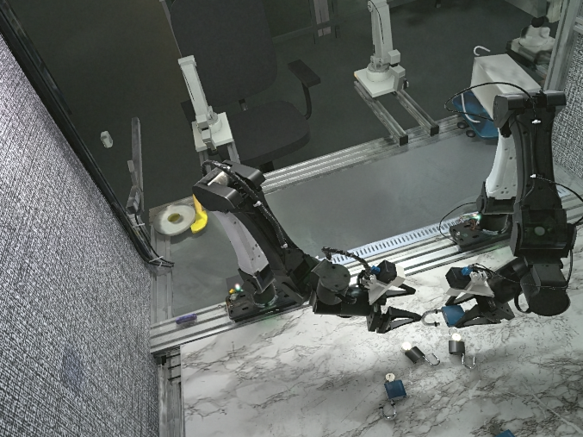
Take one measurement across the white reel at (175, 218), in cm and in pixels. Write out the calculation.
Real size ≈ 13.9 cm
Endpoints: (155, 229), (194, 209)
Size in the image = √((194 - 155)² + (229 - 209)²) = 44 px
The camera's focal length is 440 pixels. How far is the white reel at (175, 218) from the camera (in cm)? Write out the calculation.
Depth = focal length · real size / size in the image = 440 · 13.9 / 44 = 139.0 cm
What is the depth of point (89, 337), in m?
0.817
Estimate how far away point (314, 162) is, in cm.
153.1
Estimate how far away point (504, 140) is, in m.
0.883
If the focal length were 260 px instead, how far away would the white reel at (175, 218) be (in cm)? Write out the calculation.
Depth = focal length · real size / size in the image = 260 · 13.9 / 44 = 82.1 cm
